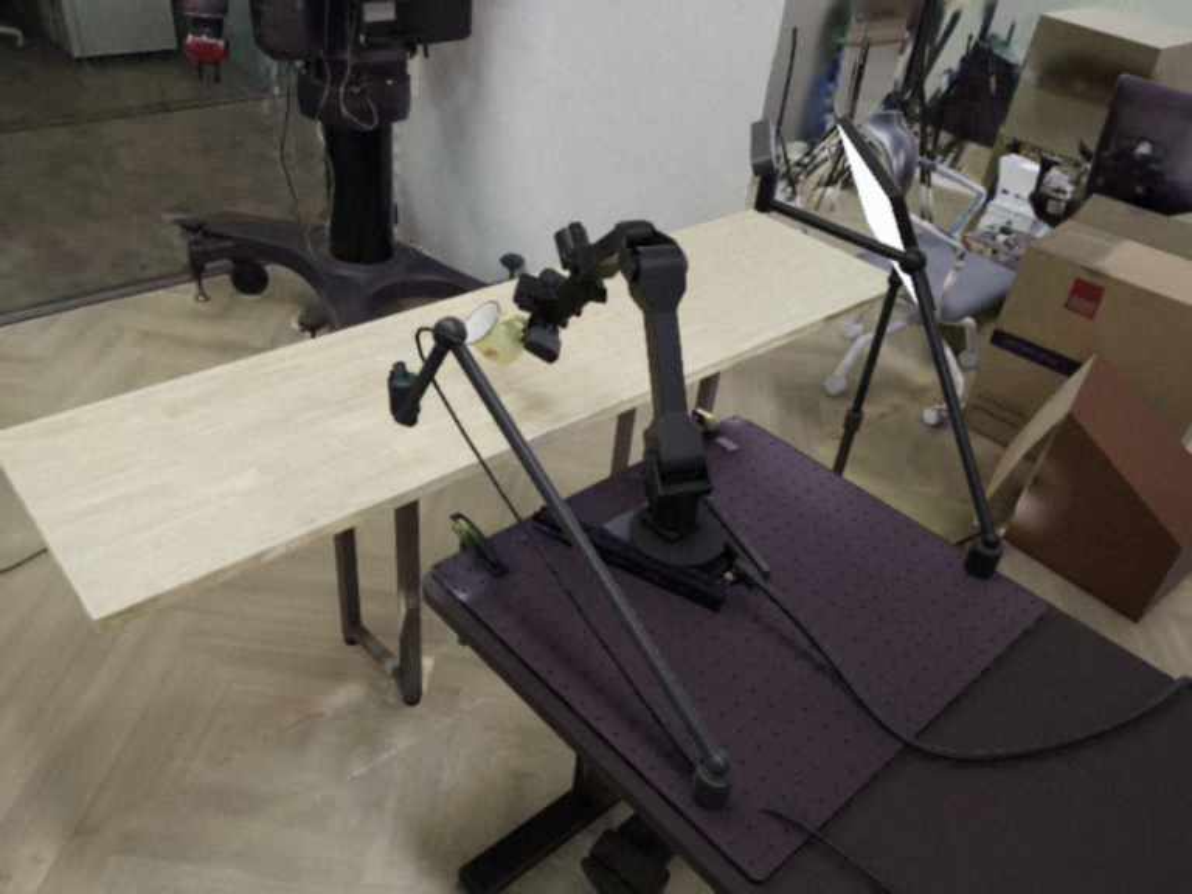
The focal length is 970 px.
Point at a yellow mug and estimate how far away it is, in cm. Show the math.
Position in the image: (503, 332)
Edges: (481, 355), (509, 313)
Span in the image = √((509 - 481)² + (355 - 313)²) = 50 px
True span ≈ 9.3 cm
Depth = focal length · true span / span in the image = 970 · 9.3 / 50 = 180.4 cm
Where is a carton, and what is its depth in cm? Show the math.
Position in the image: (1090, 475)
Edges: (1028, 422), (1180, 581)
Span in the image = √((1180 - 1028)² + (581 - 422)²) = 220 px
True span ≈ 55.5 cm
Depth = focal length · true span / span in the image = 970 · 55.5 / 220 = 244.7 cm
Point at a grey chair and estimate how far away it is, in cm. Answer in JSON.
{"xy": [989, 284], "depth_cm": 305.5}
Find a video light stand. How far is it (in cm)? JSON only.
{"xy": [848, 438], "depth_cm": 192.7}
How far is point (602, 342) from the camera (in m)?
2.025
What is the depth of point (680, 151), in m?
3.354
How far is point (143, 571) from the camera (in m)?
1.383
